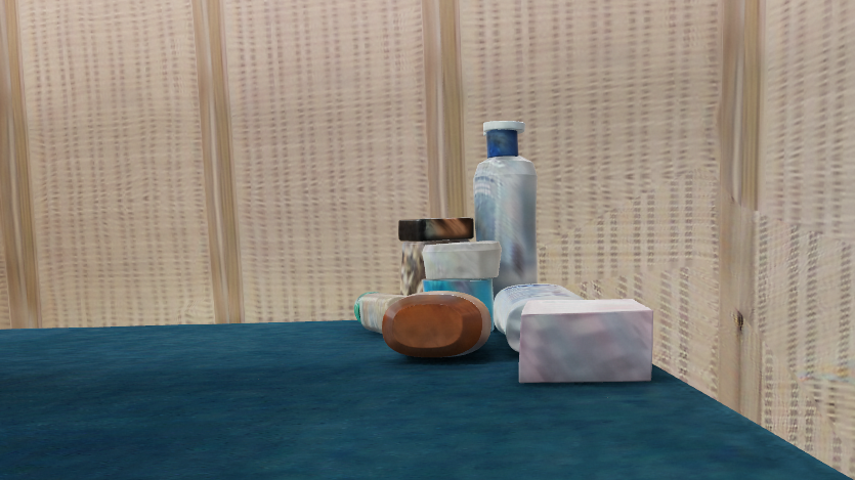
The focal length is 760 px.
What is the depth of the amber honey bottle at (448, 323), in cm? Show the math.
Actual span: about 7.3 cm
Endpoints: (381, 323), (491, 323)
Span in pixels = 491 - 381 = 110 px
Depth = focal length * actual span / span in pixels = 760 * 7.3 / 110 = 50.4 cm
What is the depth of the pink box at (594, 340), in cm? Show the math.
Actual span: about 7.1 cm
Endpoints: (520, 341), (653, 340)
Span in pixels = sqrt((653 - 520)^2 + (341 - 340)^2) = 133 px
Depth = focal length * actual span / span in pixels = 760 * 7.1 / 133 = 40.6 cm
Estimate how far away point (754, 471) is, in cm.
24.2
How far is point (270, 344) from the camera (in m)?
0.63
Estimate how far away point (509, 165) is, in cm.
71.4
